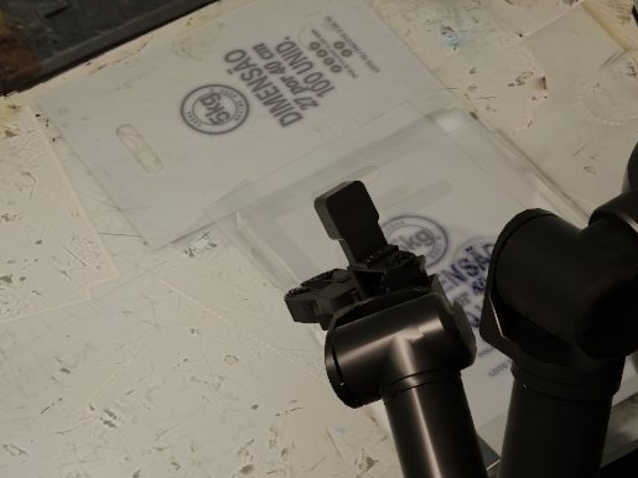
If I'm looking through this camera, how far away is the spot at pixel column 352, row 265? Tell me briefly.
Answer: Close to 2.66 metres.
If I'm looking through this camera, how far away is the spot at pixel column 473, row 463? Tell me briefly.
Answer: Close to 2.47 metres.
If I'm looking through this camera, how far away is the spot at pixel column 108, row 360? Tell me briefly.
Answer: Close to 2.92 metres.
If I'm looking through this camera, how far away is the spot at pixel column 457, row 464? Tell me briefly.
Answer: Close to 2.46 metres.
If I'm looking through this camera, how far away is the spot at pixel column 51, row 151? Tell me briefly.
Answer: Close to 3.12 metres.
